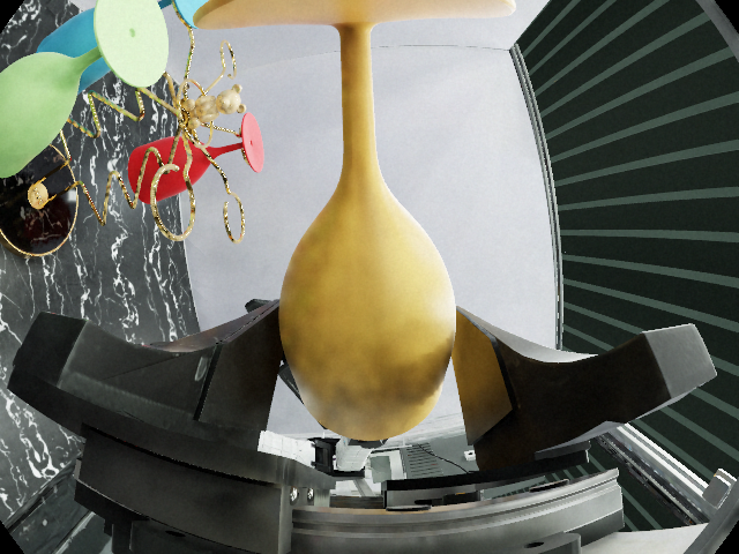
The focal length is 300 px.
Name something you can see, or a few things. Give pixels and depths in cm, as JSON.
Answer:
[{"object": "gold wine glass rack", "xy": [42, 201], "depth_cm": 21.5}, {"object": "green wine glass", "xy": [129, 45], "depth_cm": 9.5}, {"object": "red wine glass", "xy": [254, 135], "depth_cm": 33.0}, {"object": "yellow orange wine glass", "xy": [355, 285], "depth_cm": 8.8}]

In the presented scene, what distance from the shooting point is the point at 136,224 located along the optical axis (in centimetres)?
45.6

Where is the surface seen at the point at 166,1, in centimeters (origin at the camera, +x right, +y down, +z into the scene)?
(-17.0, -23.1, 13.8)

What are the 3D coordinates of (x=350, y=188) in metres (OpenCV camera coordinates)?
(-0.005, -0.025, 0.084)

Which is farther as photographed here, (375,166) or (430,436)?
(430,436)

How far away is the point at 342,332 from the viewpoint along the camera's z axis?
0.303 ft

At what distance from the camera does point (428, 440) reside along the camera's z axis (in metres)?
0.700

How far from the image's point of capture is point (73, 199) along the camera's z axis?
0.277m

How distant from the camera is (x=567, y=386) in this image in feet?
0.181

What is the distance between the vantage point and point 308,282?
0.094m

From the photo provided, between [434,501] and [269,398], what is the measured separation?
8.0 centimetres

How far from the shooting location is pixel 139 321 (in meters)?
0.438

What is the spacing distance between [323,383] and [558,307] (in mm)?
846

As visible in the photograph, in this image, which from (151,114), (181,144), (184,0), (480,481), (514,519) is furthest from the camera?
(151,114)

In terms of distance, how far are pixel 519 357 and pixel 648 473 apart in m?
0.718

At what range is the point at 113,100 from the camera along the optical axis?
35.4 centimetres

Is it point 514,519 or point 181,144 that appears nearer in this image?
point 514,519

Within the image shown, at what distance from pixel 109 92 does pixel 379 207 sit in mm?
623
